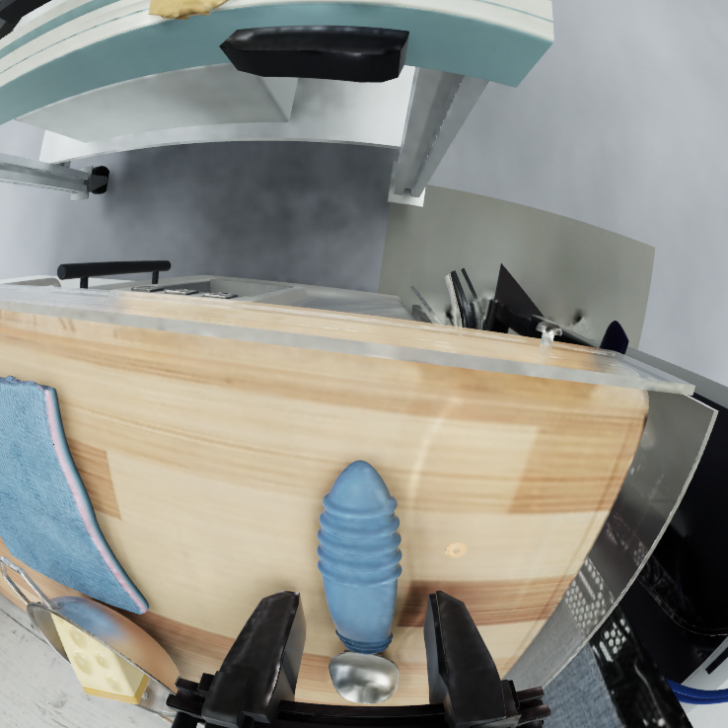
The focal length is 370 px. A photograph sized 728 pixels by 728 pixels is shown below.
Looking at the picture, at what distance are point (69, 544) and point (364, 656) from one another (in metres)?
0.13

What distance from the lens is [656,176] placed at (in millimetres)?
495

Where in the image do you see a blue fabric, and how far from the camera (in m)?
(77, 554), 0.107 m

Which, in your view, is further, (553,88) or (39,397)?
(553,88)

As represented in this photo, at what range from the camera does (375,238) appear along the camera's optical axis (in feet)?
1.85

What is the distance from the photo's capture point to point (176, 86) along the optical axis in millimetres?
250

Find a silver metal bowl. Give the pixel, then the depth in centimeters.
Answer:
[106, 628], 10.0 centimeters

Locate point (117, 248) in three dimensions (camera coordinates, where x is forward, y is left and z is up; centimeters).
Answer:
(57.9, 48.3, 22.1)

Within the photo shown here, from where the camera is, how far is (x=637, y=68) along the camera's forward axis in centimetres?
43.0

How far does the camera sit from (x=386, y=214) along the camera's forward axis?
0.55m

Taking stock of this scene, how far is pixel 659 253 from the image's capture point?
53.6 centimetres

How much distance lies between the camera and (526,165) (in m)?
0.52

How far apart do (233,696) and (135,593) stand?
88mm

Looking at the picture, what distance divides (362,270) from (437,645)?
55.1 centimetres

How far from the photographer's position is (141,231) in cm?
57.0

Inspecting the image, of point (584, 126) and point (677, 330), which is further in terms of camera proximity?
point (677, 330)

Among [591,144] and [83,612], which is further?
[591,144]

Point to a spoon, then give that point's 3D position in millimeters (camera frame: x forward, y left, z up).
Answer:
(346,570), at (85, 5, -54)

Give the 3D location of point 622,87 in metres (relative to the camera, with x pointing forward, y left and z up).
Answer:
(0.450, -0.515, 0.555)

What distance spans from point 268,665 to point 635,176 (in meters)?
0.82
